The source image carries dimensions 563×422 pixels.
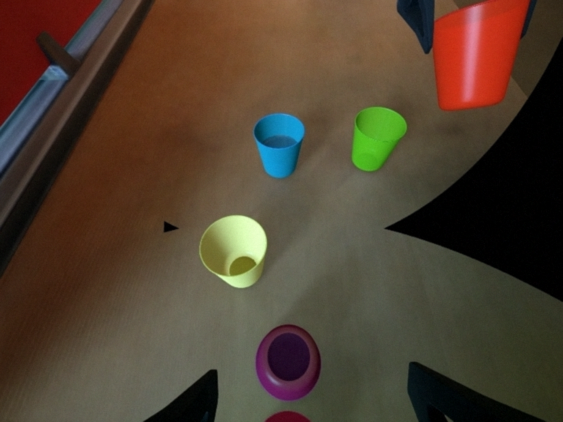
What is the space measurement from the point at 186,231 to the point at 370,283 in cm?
27.8

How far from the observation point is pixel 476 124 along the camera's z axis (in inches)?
20.76

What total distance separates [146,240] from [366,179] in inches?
14.33

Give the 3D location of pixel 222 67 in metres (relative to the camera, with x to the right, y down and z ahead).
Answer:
(-0.141, -0.343, 0.646)

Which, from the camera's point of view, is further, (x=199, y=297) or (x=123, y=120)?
(x=123, y=120)

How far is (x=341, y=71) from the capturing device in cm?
63.0

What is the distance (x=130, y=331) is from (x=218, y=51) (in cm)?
65.5

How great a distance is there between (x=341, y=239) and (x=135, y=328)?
300 millimetres

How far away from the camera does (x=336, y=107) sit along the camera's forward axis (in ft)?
1.84

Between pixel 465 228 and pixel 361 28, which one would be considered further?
pixel 361 28

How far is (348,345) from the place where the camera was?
0.33 metres

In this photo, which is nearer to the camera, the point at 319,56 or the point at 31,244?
the point at 31,244

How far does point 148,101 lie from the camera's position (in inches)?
22.92

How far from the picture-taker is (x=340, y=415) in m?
0.29

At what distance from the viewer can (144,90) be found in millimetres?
603

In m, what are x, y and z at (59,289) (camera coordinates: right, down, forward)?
(-0.304, 0.107, 0.369)

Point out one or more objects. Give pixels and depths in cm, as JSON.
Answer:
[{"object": "yellow plastic cup", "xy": [245, 250], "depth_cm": 39.0}, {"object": "purple plastic cup", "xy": [281, 367], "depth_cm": 24.3}, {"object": "green plastic cup", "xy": [372, 121], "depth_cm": 45.2}, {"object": "blue plastic cup", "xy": [289, 133], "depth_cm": 44.9}, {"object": "red plastic cup", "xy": [471, 62], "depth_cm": 24.4}]

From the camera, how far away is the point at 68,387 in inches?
12.16
